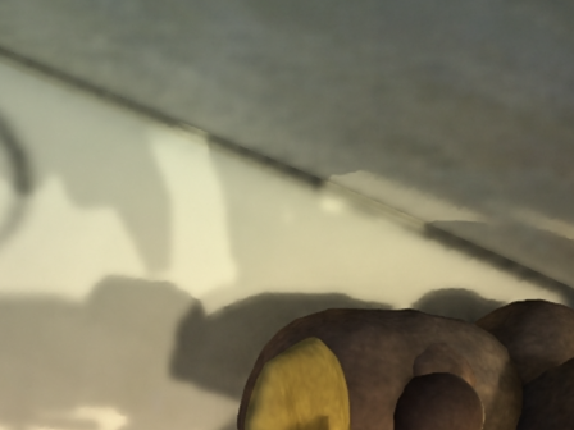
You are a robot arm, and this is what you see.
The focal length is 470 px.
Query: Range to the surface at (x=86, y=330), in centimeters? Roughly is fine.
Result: 13 cm
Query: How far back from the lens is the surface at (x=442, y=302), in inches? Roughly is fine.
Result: 6 in
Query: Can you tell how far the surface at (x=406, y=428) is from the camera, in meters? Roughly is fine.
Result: 0.09 m
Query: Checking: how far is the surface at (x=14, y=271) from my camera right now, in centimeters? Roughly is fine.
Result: 12 cm
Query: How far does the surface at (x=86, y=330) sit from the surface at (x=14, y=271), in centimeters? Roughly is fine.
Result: 3 cm
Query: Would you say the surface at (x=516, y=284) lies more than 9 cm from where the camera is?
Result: Yes
